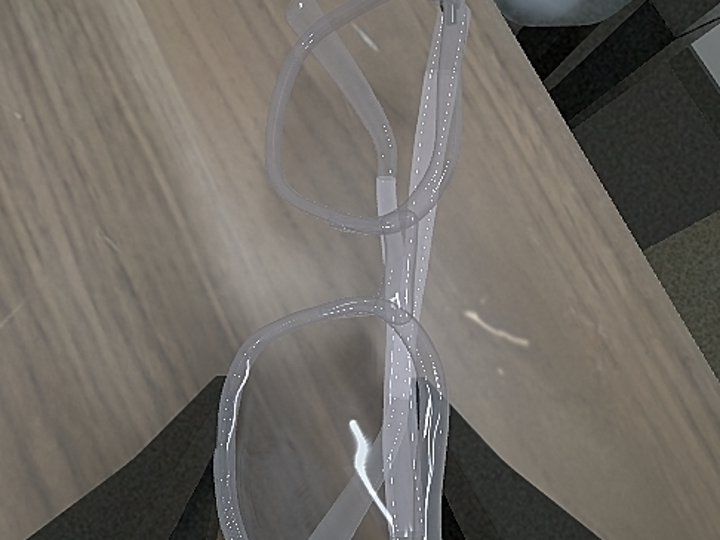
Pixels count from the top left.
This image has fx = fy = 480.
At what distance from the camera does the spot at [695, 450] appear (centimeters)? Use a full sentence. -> The camera's distance to the spot at [695, 450] comes out to 15.1 centimetres.
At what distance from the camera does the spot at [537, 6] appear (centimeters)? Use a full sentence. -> The camera's distance to the spot at [537, 6] comes out to 41.0 centimetres.
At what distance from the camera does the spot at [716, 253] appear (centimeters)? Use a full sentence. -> The camera's distance to the spot at [716, 253] comes out to 112.3 centimetres.
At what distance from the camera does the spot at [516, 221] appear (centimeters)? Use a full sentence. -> The camera's distance to the spot at [516, 221] comes out to 15.3 centimetres.
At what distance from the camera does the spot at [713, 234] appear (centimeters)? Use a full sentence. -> The camera's distance to the spot at [713, 234] comes out to 112.7 centimetres.
